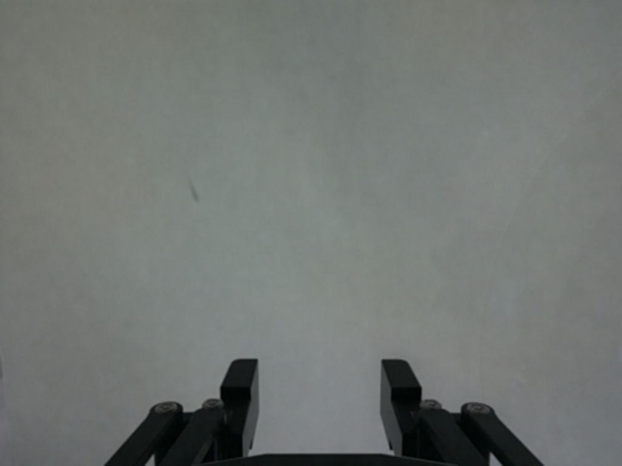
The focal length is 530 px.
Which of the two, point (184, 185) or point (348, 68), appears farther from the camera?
point (184, 185)

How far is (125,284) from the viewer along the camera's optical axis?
0.937 feet

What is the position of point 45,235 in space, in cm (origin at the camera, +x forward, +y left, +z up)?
(31.9, 15.9, -0.2)

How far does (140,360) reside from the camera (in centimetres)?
28.8

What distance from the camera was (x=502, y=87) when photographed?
171 millimetres

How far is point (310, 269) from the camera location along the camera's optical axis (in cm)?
22.0

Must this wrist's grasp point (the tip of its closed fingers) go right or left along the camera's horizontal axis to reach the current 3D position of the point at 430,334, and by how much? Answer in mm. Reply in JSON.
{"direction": "right", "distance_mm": 42}

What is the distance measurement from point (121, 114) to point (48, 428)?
217 millimetres

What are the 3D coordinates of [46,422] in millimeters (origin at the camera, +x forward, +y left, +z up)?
(348, 173, -124)

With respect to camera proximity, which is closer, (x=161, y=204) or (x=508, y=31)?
(x=508, y=31)

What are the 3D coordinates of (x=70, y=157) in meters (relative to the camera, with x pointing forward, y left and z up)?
(0.296, 0.134, 0.042)

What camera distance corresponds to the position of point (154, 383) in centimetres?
28.4

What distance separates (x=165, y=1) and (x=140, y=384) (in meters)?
0.197

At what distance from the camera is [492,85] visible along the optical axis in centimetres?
17.3

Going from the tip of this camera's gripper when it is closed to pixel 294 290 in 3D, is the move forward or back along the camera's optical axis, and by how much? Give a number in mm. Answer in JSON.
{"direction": "forward", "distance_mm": 72}

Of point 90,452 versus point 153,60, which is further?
point 90,452

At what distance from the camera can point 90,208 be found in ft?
0.959

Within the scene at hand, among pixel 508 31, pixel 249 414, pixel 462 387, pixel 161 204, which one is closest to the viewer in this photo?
pixel 249 414

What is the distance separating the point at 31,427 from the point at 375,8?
345 millimetres

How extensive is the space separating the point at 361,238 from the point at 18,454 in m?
0.321

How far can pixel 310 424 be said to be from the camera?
0.232 metres

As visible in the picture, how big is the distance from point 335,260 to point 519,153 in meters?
0.080

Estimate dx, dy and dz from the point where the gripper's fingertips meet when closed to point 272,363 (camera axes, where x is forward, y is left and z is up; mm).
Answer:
(84, 20, -14)

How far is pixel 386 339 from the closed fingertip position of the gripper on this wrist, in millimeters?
58

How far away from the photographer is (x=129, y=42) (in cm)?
25.8

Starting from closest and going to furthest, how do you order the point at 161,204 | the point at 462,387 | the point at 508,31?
1. the point at 508,31
2. the point at 462,387
3. the point at 161,204

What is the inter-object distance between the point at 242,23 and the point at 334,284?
0.115 metres
